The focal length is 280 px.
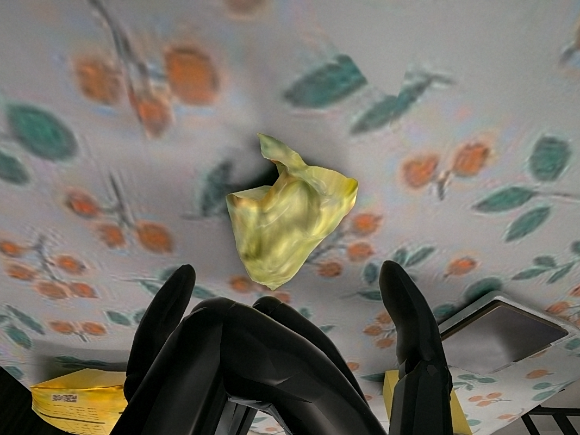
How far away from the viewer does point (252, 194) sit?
16.3 cm

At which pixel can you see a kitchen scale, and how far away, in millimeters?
(497, 326), 248 millimeters

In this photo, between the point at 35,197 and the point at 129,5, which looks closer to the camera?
the point at 129,5

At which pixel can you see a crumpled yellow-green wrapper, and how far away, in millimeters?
[264, 247], 169 millimeters

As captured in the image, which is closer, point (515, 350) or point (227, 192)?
point (227, 192)

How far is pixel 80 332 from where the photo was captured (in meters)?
0.290

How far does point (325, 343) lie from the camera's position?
0.294ft

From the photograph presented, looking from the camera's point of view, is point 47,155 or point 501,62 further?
point 47,155

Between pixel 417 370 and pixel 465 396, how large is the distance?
397 mm

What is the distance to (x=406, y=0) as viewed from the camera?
0.122 meters

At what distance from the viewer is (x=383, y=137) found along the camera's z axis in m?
0.160

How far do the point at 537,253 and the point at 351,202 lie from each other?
0.169 m

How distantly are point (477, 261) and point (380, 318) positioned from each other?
0.335 ft

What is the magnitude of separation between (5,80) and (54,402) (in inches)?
12.93

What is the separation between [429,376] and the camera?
0.097 meters

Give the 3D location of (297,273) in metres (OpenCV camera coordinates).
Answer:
(0.006, 0.047, 0.233)

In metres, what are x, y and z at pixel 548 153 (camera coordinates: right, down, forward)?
(0.156, -0.038, 0.165)

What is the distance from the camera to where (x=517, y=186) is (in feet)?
0.587

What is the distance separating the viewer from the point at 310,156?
0.552ft
